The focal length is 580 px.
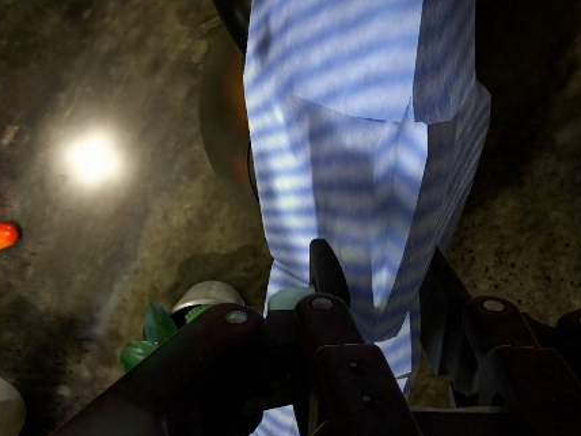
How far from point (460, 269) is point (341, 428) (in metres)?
0.463

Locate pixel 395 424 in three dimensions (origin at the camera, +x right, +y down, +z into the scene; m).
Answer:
(0.015, 0.030, 0.083)

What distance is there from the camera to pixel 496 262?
521 mm

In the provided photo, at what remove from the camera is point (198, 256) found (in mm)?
513

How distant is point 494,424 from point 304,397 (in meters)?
0.044

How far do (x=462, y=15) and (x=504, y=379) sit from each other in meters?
0.082

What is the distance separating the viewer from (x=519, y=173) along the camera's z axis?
19.33 inches

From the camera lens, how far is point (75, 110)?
1.525 feet

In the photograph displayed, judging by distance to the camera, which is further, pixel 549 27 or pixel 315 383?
pixel 549 27

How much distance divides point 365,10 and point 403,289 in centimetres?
6.3

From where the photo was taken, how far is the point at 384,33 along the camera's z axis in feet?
0.395

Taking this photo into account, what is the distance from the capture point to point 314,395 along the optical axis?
0.104 meters

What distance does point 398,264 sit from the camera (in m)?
0.134

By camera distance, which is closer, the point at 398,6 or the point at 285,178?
the point at 398,6

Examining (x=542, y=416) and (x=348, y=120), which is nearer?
(x=542, y=416)

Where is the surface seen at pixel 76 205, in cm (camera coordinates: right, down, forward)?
(-18.4, -1.0, 49.4)

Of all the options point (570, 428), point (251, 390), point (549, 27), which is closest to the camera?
point (570, 428)

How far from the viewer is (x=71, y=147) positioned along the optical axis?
475mm

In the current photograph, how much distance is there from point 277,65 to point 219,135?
0.512 feet

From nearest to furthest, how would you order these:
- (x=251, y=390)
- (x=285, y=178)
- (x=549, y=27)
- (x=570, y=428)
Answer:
1. (x=570, y=428)
2. (x=251, y=390)
3. (x=285, y=178)
4. (x=549, y=27)

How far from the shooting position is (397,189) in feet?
0.429

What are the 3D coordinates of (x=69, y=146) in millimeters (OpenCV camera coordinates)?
(-181, -58, 475)

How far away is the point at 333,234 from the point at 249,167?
0.425 ft
